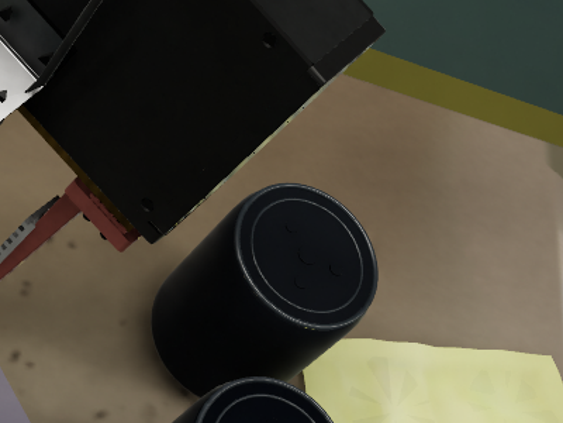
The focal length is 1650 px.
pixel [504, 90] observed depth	202.7 cm.
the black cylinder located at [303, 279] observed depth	66.4 cm.
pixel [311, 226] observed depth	68.1 cm.
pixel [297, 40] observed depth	45.1 cm.
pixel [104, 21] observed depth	47.3 cm.
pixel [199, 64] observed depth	46.4 cm.
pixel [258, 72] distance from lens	45.6 cm.
